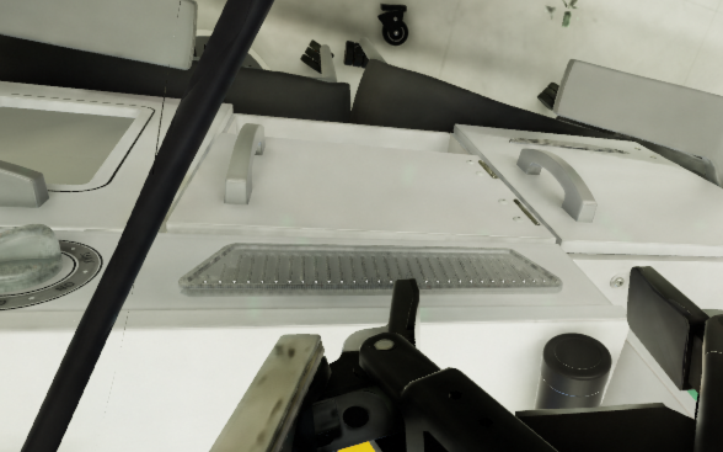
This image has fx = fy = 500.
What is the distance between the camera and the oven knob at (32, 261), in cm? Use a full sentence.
From where the picture was taken, the oven knob at (32, 261) is about 24.3 cm away.
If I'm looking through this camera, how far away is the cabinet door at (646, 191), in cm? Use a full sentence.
In this image, the depth of the cabinet door at (646, 191) is roughly 42.8 cm.
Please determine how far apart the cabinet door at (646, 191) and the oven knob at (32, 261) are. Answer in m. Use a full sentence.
The cabinet door at (646, 191) and the oven knob at (32, 261) are 0.450 m apart.
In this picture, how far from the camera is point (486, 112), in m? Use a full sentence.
The depth of point (486, 112) is 0.619 m.
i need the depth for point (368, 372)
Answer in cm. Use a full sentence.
Along the camera's viewing axis, point (368, 372) is 11.4 cm out.
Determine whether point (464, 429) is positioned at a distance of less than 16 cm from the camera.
yes
